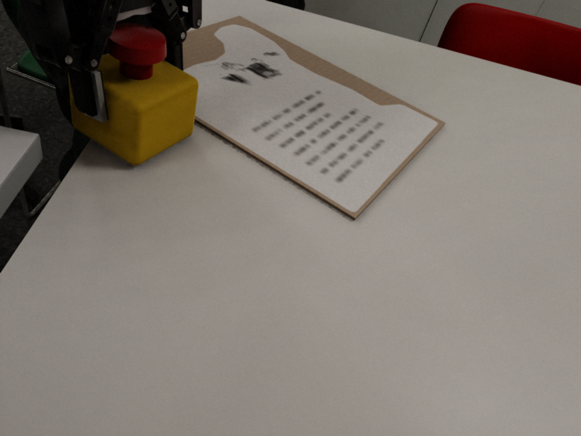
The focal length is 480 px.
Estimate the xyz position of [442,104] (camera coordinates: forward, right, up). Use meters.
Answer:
(0.570, 0.180, 0.134)

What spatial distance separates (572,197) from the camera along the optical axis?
1.595 feet

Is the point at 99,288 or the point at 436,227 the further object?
the point at 436,227

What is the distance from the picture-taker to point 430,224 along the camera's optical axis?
0.403 meters

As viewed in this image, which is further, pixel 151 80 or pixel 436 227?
pixel 436 227

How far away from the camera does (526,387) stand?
307mm

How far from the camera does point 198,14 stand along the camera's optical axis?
1.248 ft

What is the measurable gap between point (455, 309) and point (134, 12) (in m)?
0.304

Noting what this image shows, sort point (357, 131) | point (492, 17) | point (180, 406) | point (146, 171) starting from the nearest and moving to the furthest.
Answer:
point (180, 406), point (146, 171), point (357, 131), point (492, 17)

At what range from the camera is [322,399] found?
0.270 m

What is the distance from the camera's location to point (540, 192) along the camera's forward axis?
0.480m

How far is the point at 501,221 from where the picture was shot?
43.0cm

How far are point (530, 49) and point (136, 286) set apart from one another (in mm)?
834

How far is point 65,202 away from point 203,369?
0.507ft

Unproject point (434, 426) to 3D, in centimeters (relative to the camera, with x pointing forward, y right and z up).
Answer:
(27.4, 8.1, -11.8)

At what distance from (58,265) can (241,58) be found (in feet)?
1.060

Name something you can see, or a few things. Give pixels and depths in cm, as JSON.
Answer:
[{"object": "cardboard sheet", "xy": [259, 100], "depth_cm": 47.4}]

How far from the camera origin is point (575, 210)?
0.471 meters
